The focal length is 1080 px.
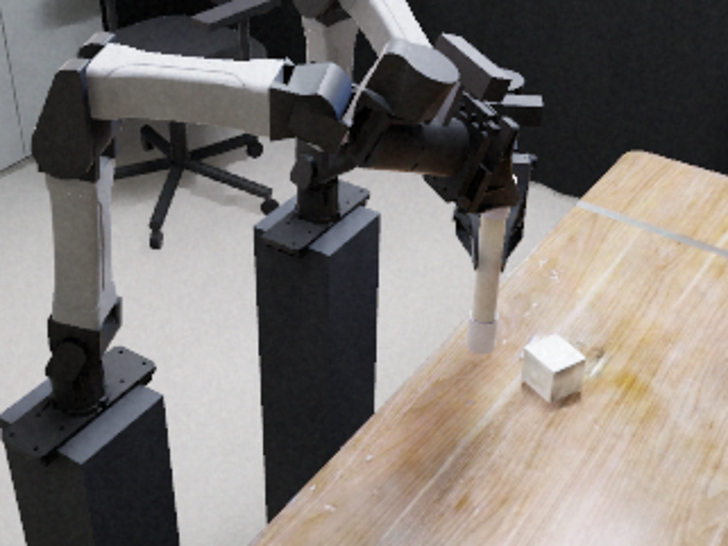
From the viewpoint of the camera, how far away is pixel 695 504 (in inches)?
47.16

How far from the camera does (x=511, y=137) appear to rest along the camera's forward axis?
1.030 meters

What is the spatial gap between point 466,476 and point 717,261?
0.578m

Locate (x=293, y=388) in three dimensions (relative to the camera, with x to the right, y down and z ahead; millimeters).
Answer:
(-115, 187, 1767)

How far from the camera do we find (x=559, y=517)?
1.177 metres

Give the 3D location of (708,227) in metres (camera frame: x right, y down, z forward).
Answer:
(0.514, -0.069, 1.643)

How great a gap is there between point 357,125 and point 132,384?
49.8cm

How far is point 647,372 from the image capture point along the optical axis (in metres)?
1.371

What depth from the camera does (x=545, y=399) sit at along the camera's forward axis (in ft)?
4.351

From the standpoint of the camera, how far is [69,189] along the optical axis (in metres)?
1.077

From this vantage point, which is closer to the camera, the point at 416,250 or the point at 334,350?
the point at 334,350

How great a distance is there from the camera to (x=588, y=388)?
4.411 feet

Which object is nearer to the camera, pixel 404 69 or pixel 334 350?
pixel 404 69

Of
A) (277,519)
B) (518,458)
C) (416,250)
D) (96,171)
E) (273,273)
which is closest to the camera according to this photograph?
(96,171)

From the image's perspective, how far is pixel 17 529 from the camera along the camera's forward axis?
7.407 feet

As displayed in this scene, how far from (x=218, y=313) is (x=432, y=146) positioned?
1.917 metres

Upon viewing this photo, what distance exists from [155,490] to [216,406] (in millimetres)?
1200
